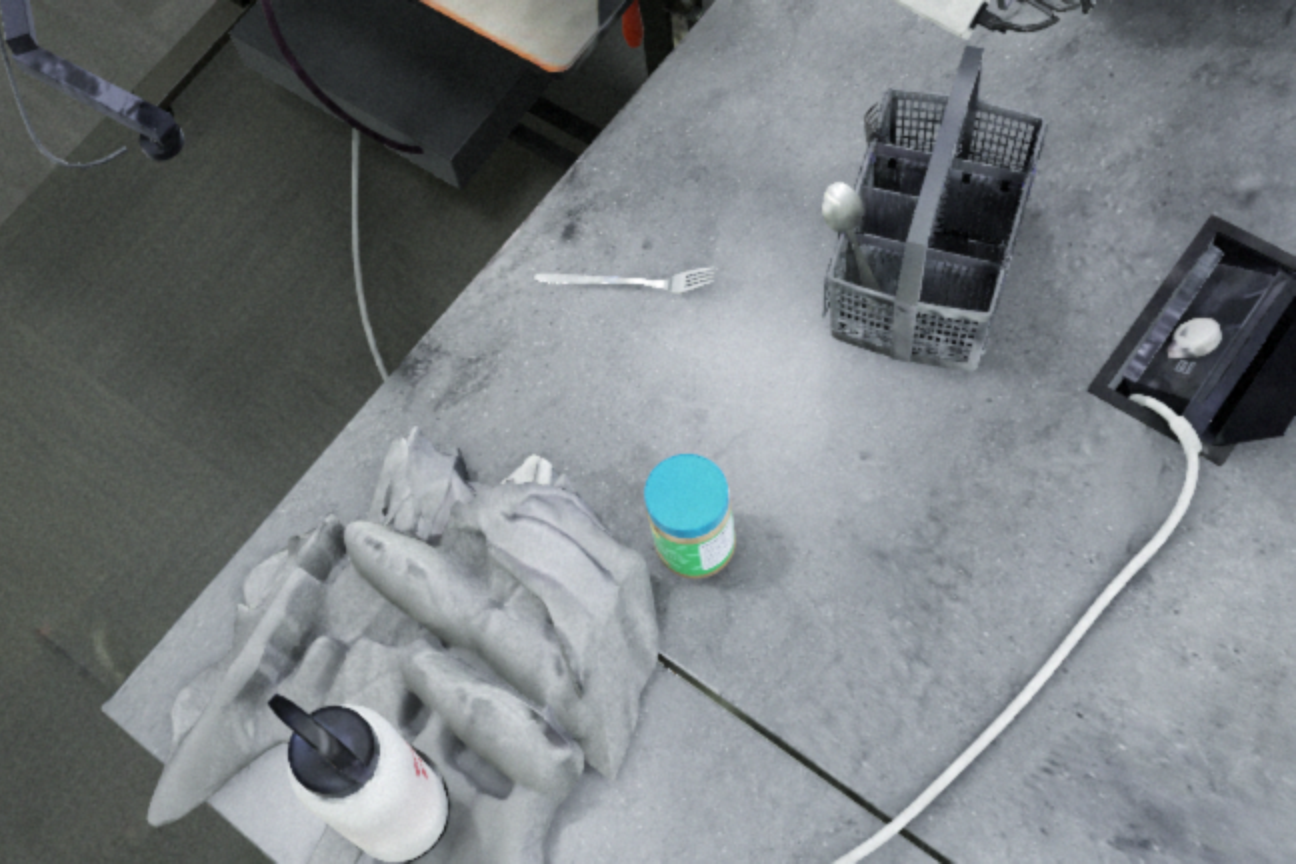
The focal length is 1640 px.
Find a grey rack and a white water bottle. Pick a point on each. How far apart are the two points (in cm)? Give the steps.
Grey rack: at (979, 203), depth ≈ 156.3 cm
White water bottle: at (409, 785), depth ≈ 131.5 cm
Gap across the image ≈ 72.4 cm
Depth gap = 156.3 - 131.5 = 24.8 cm
Distance = √(gap across the image² + depth gap²) = √(72.4² + 24.8²) = 76.5 cm
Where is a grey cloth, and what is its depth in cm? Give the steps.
Position in the image: (553, 681)
Opposite edges: (236, 613), (637, 713)
Size in the image = √((637 - 236)² + (713 - 613)²) = 413 px
Physical size ≈ 38.3 cm
Depth = focal length × physical size / size in the image = 1640 × 38.3 / 413 = 152.1 cm
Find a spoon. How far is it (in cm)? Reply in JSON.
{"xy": [849, 203], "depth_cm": 147.2}
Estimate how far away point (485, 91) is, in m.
2.603
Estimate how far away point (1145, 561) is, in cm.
144.1
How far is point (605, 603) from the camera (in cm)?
143.0
